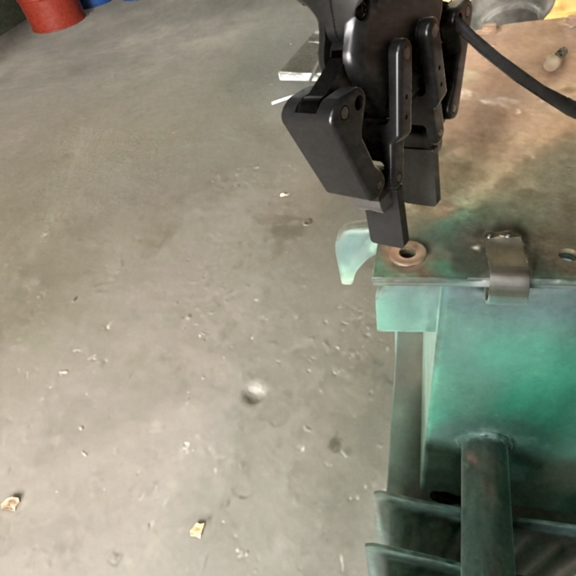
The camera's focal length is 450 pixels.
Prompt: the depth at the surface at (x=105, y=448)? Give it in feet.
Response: approximately 4.6 ft

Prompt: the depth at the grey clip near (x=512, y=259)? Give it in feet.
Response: approximately 0.9 ft

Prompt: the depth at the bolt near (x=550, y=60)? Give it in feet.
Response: approximately 1.4 ft

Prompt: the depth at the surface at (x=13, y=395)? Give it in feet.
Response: approximately 5.2 ft

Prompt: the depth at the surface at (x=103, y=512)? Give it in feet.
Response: approximately 4.1 ft

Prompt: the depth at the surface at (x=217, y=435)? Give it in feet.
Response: approximately 4.5 ft

